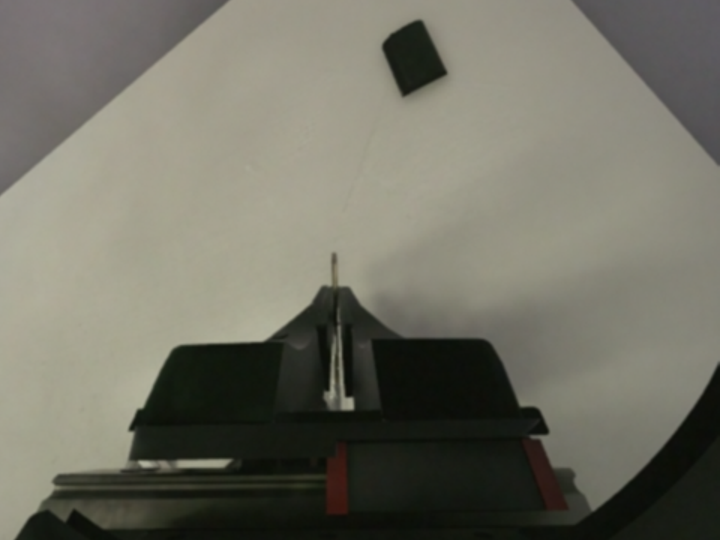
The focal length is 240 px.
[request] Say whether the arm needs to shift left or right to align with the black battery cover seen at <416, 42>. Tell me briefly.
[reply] I'm going with right.
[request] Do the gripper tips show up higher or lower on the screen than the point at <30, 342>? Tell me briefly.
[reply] In the picture, the gripper tips appear higher than the point at <30, 342>.
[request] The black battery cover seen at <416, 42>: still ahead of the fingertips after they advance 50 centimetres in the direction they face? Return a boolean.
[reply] False
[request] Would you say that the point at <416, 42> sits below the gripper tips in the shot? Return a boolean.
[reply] False.
